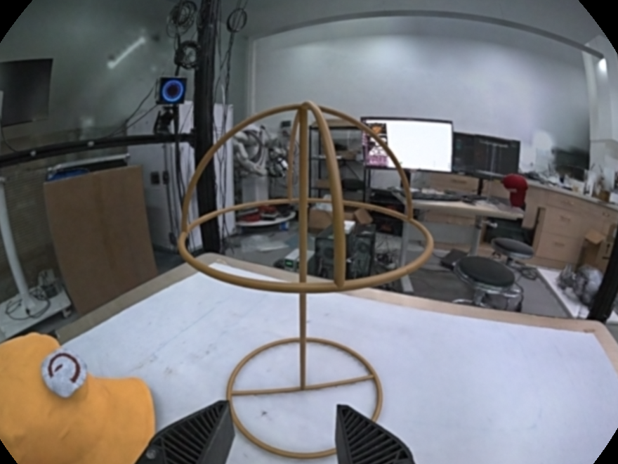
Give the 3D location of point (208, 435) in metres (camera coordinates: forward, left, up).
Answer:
(0.071, 0.040, -0.081)

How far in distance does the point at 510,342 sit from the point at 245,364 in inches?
14.15

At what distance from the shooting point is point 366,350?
27.7 cm

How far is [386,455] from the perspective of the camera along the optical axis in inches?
2.58

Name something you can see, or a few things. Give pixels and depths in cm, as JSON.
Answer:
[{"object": "brown wire hat stand", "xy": [404, 271], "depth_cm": 9.9}]

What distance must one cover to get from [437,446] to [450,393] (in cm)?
6.9

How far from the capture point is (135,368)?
21.8cm

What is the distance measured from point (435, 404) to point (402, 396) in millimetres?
38

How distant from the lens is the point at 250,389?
0.718 ft

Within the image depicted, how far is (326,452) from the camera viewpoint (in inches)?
5.83

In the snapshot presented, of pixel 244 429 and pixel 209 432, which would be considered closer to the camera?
pixel 209 432

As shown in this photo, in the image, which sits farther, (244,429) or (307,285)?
(244,429)

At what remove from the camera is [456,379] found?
213mm

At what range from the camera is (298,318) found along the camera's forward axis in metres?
0.343

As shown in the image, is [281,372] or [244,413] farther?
[281,372]

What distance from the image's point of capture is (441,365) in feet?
0.780

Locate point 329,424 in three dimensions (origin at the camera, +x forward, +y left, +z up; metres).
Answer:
(0.181, -0.020, -0.174)

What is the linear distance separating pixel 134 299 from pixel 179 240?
39.3 centimetres
